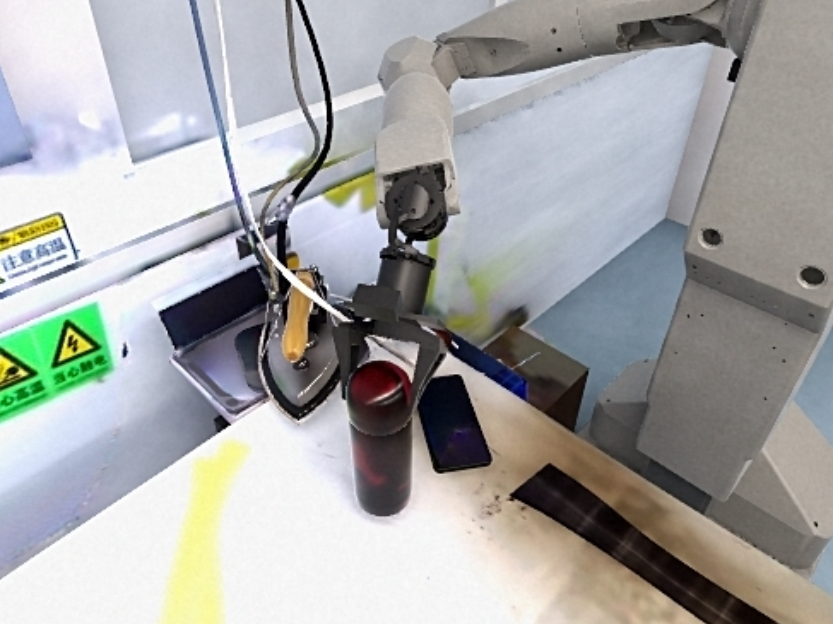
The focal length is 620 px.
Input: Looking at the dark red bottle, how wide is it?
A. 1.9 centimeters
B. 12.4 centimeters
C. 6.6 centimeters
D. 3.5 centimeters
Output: C.
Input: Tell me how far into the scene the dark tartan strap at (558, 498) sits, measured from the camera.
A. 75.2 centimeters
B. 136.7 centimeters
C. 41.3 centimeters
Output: A.
